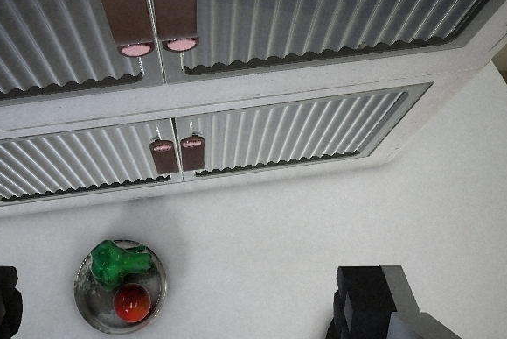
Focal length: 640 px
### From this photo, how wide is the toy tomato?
36 mm

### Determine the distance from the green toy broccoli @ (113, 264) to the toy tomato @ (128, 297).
36 mm

